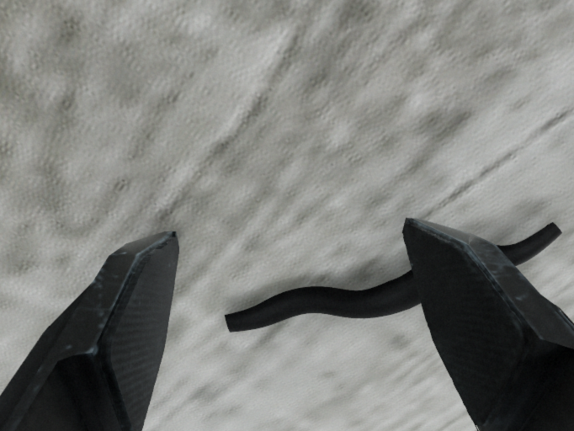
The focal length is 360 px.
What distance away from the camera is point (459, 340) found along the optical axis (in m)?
0.08

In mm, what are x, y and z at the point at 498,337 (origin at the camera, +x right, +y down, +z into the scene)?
(37, 22, 65)

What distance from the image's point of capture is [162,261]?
8.5 cm

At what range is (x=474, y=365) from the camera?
0.236 feet

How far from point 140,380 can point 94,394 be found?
0.01 m

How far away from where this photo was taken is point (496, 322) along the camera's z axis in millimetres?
65

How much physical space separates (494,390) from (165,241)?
78 millimetres

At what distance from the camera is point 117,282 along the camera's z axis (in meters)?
0.07

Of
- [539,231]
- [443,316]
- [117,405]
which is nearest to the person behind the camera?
[117,405]

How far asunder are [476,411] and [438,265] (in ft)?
0.10

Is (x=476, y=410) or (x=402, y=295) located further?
(x=402, y=295)

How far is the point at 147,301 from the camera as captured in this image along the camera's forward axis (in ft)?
0.24

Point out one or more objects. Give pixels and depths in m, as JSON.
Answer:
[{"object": "black strip", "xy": [385, 302], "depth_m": 0.111}]

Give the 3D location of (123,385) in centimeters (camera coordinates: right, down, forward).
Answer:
(-2.8, 2.9, 6.0)

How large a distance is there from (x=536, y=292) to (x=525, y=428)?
24mm

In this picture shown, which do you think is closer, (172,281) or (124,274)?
(124,274)

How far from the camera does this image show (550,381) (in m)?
0.06

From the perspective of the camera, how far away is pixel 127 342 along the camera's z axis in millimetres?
62
